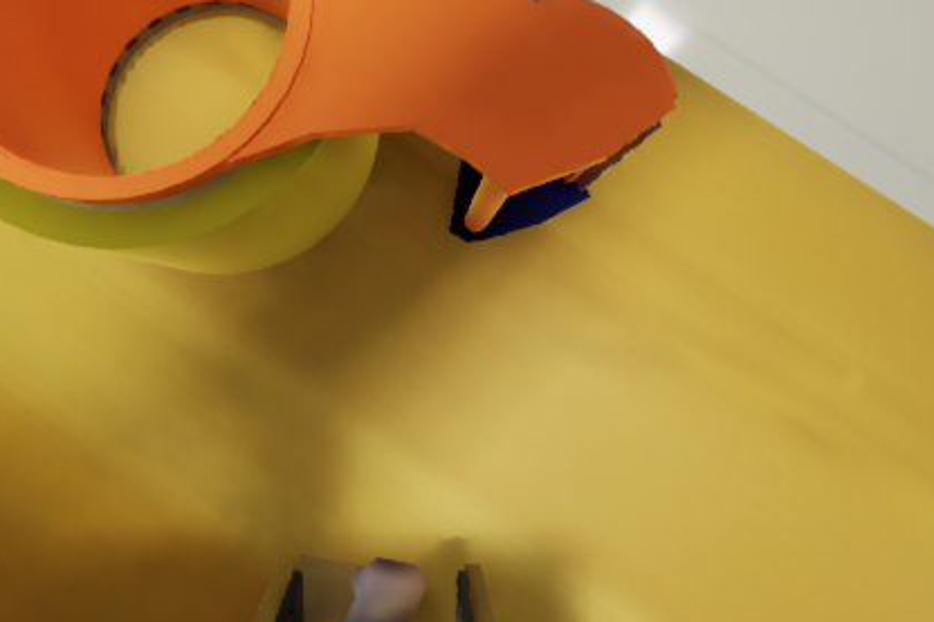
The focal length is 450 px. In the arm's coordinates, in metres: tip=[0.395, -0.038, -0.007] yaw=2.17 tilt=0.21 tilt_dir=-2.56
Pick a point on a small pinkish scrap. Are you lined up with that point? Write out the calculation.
Small pinkish scrap: pixel (376, 596)
Going straight down, the gripper lands at: (382, 594)
Error right in the picture ≈ -0.002 m
Error up in the picture ≈ 0.000 m
Picture right, in the arm's axes = (cos(yaw), sin(yaw)) = (cos(2.17), sin(2.17)) = (-0.564, 0.826)
Picture up, in the arm's axes = (-sin(yaw), cos(yaw)) = (-0.826, -0.564)
Move = error right · picture right + error up · picture up = -0.002 · (-0.564, 0.826) + 0.000 · (-0.826, -0.564) = (0.001, -0.002) m
Goal = tip + move = (0.395, -0.038) + (0.001, -0.002) = (0.396, -0.040) m
Distance to move = √(0.001² + (-0.002)²) = 0.002 m
Lined up (within 0.02 m)? 0.002 < 0.02, so yes
